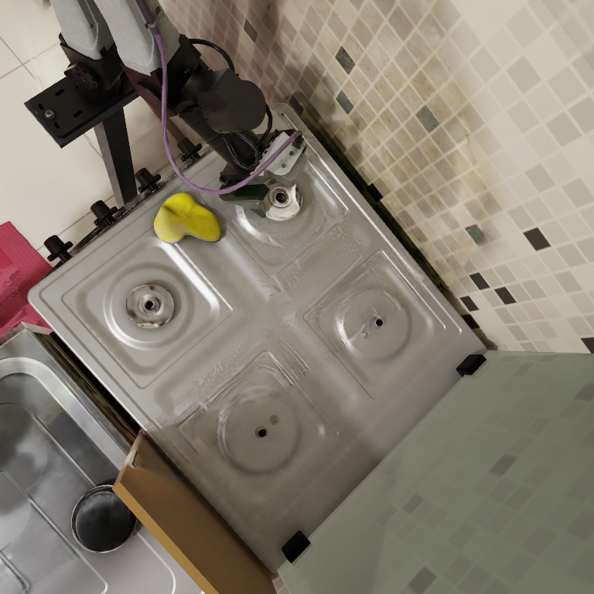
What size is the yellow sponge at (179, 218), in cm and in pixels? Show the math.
Real size ≈ 9.2 cm
Edges: (154, 219), (216, 217)
Size in the image = √((216 − 154)² + (219 − 217)²) = 62 px
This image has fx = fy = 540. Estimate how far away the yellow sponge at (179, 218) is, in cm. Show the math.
Depth = focal length × real size / size in the image = 540 × 9.2 / 62 = 80.1 cm
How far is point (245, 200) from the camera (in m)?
0.76
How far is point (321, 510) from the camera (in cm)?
83.3
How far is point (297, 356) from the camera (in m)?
0.86
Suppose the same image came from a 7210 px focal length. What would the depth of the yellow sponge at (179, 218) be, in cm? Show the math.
Depth = focal length × real size / size in the image = 7210 × 9.2 / 62 = 1069.9 cm
